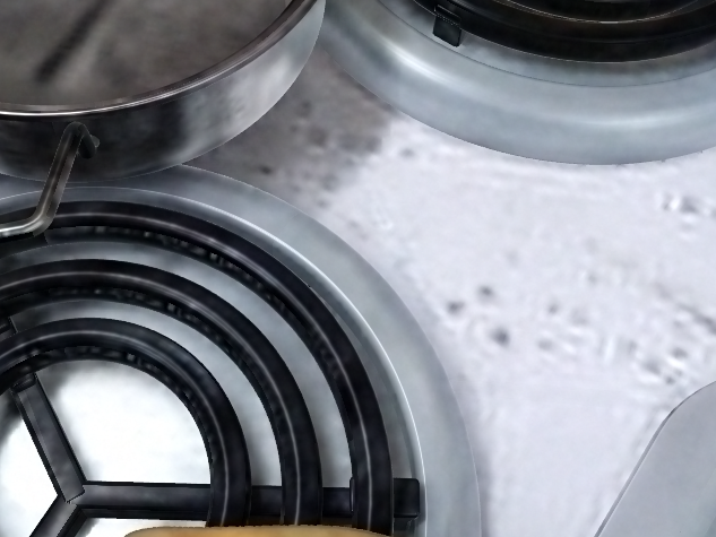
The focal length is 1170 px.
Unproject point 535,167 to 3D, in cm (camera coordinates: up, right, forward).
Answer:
(2.0, 3.5, 23.1)

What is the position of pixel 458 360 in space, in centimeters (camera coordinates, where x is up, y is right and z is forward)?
(-1.7, 1.8, 21.3)

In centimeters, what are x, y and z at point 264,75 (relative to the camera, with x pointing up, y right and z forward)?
(3.4, -1.6, 20.3)

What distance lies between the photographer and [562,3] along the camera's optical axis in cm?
22.8

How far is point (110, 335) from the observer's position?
0.19 meters

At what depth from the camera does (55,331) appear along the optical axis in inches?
7.56

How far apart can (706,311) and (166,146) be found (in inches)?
4.10

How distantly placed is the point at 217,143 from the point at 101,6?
0.05m

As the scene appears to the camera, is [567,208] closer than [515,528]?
No

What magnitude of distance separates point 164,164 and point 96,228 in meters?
0.02

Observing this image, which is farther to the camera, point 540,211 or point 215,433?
point 540,211

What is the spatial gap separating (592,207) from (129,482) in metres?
0.10

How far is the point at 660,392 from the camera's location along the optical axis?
21.2 centimetres

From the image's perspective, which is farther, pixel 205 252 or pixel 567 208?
pixel 567 208

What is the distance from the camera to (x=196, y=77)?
0.621 ft

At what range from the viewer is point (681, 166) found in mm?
233

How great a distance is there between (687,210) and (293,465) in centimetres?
9.6

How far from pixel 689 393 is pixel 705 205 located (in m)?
0.04

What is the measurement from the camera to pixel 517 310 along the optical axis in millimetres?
218

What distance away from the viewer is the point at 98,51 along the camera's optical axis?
22.5 centimetres

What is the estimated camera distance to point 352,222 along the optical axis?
22.4 centimetres
